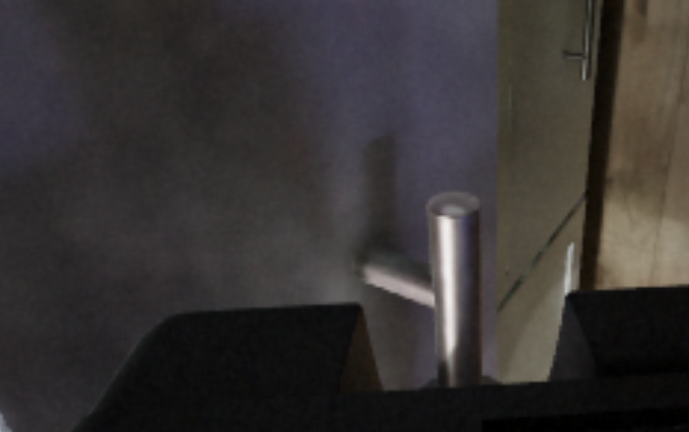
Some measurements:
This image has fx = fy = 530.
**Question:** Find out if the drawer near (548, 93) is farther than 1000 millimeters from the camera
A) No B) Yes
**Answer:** A

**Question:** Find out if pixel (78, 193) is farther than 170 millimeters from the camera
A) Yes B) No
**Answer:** B

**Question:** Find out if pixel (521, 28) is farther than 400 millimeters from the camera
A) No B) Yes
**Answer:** B

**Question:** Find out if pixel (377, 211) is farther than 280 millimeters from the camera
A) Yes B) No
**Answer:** B

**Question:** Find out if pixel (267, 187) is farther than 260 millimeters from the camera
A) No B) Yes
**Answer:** A

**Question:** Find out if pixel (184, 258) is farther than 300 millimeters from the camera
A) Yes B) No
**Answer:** B

